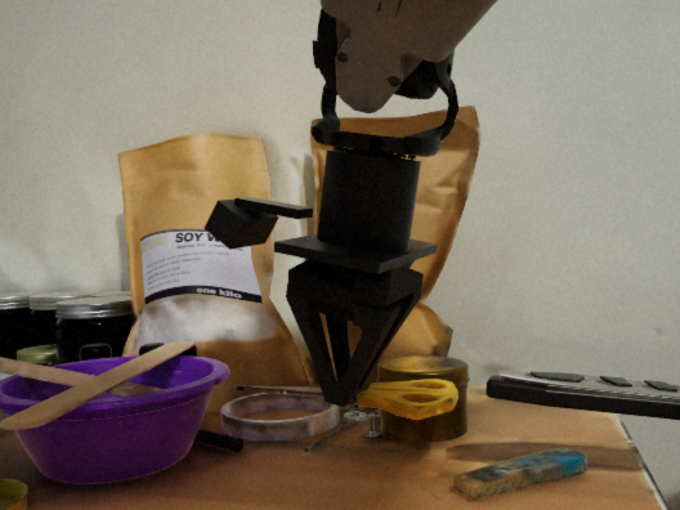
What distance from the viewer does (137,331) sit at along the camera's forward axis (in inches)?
22.45

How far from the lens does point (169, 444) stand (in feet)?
1.312

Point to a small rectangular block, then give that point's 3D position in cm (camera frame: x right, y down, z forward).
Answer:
[496,477], at (8.8, 12.5, 35.1)

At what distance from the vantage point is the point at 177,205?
0.597 meters

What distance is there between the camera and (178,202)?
59.9 cm

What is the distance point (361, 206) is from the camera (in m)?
0.358

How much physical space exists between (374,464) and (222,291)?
23.0 cm

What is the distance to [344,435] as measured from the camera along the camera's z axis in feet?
1.535

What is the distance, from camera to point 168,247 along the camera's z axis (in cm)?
57.1

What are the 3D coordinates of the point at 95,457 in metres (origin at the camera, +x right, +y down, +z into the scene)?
(-0.147, 0.122, 0.378)

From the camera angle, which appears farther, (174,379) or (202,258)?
(202,258)

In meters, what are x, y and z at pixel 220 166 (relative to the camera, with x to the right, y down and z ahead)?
(-0.118, -0.087, 0.630)

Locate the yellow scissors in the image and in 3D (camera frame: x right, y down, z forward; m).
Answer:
[430,396], at (0.055, 0.086, 0.381)

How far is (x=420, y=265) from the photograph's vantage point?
0.514 meters

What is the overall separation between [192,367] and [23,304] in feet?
1.040

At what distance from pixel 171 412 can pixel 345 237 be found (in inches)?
6.11

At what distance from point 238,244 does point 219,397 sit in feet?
0.619

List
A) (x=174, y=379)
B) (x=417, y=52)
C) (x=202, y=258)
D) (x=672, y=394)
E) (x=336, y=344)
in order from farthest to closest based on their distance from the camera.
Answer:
(x=202, y=258), (x=174, y=379), (x=336, y=344), (x=672, y=394), (x=417, y=52)

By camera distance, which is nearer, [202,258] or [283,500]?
[283,500]
